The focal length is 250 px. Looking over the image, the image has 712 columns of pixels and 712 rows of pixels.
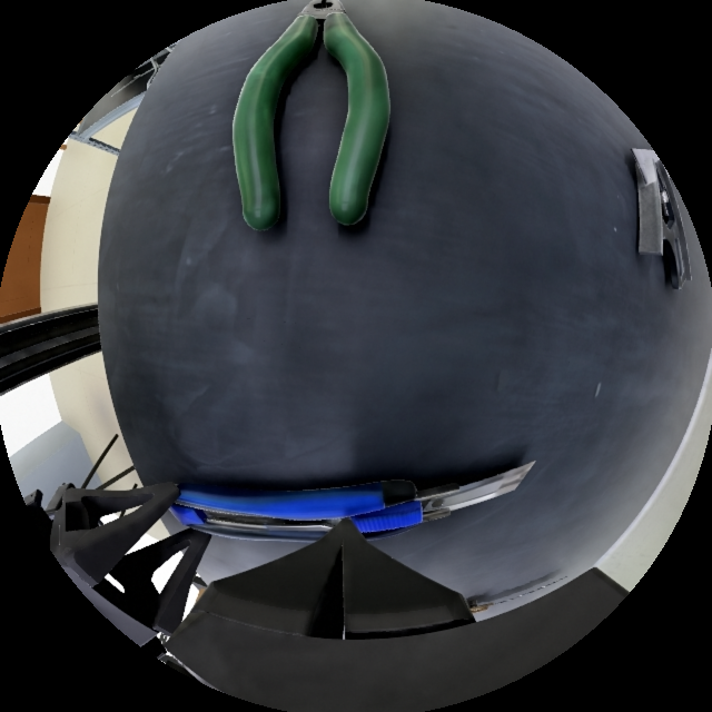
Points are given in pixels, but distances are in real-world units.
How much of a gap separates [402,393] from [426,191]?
0.077 m

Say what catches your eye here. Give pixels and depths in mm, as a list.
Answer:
- green handled pliers [371,127]: 54 mm
- blue utility knife [270,522]: 106 mm

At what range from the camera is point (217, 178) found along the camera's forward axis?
0.232 ft

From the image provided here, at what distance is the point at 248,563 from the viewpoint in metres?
0.137

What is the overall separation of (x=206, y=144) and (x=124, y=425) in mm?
160

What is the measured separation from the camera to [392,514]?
0.301 ft

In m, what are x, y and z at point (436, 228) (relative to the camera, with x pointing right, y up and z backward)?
(0.029, 0.045, -0.078)

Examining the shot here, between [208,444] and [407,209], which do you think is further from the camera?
[208,444]

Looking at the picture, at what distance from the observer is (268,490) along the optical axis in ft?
0.360

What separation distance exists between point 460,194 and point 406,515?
132mm

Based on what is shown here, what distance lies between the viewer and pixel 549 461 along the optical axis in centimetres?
10.7

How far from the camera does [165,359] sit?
0.091 metres

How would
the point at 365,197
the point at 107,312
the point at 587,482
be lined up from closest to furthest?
1. the point at 365,197
2. the point at 107,312
3. the point at 587,482

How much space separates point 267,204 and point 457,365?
0.088 metres

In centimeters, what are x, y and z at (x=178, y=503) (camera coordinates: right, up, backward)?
(-10.2, -8.5, -10.0)

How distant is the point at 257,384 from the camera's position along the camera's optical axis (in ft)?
0.307

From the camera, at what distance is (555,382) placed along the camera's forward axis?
0.094 m
